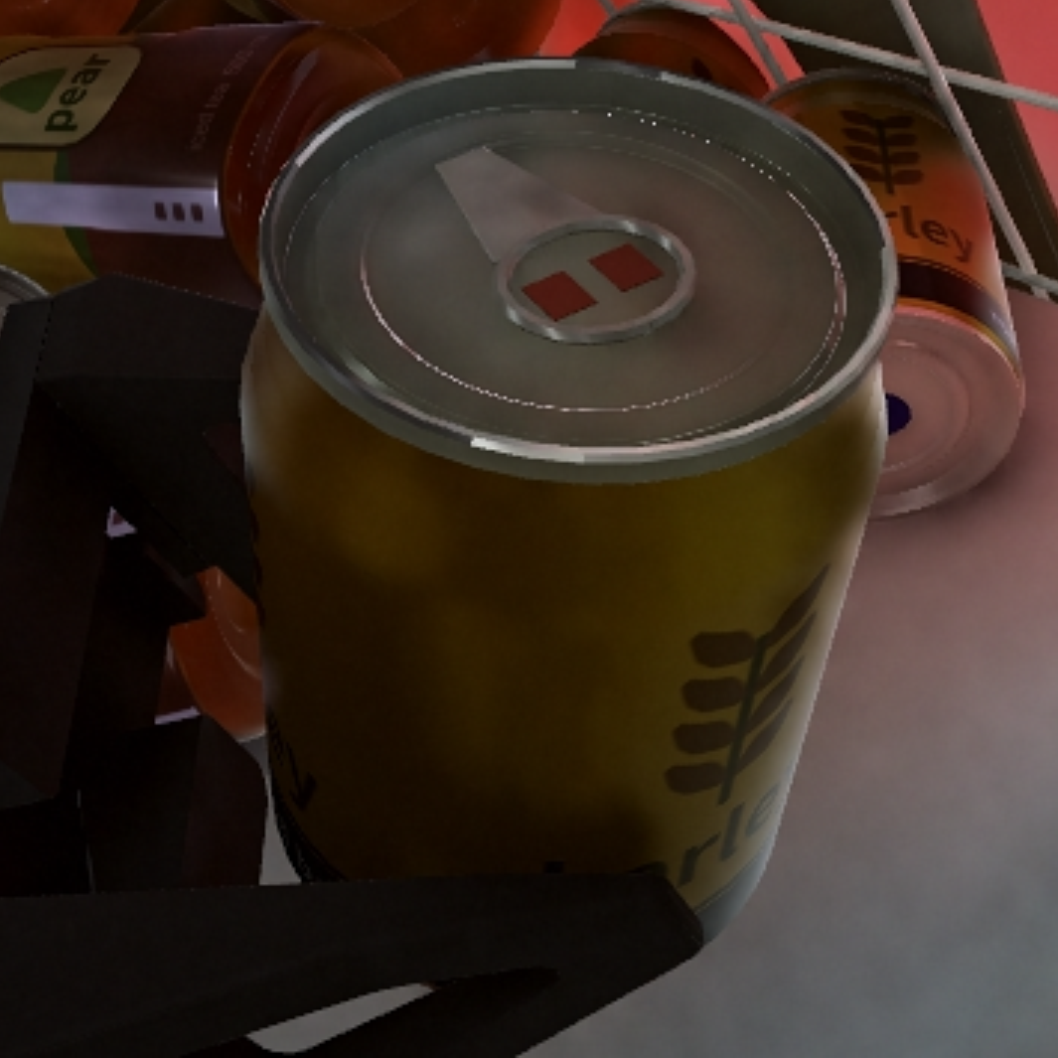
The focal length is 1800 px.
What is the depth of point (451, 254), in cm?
17.4
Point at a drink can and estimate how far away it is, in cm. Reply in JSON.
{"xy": [639, 618], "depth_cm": 16.2}
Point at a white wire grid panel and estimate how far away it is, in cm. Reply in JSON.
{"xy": [940, 75], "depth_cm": 40.2}
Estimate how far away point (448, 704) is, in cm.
17.3
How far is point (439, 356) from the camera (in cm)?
16.4
